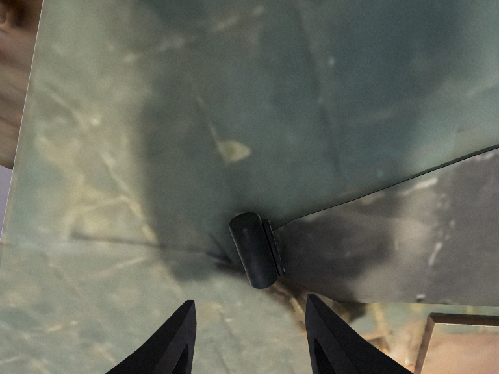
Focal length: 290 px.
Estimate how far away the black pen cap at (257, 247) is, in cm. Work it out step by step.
True size ≈ 3.4 cm
Opposite edges: (244, 213), (272, 284)
Size in the image = √((272 - 244)² + (284 - 213)²) = 76 px
Depth = focal length · true size / size in the image = 290 · 3.4 / 76 = 13.0 cm
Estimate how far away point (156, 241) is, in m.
0.134
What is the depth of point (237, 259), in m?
0.138
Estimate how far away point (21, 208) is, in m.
0.127
